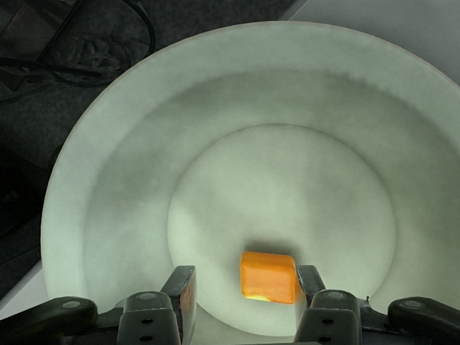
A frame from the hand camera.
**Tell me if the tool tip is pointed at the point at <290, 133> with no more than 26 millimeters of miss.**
No.

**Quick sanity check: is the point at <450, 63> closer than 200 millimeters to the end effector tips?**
Yes.

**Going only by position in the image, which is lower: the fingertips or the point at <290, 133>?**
The fingertips.

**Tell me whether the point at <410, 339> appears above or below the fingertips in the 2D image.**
Below.

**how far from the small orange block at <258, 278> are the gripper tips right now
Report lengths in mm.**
12

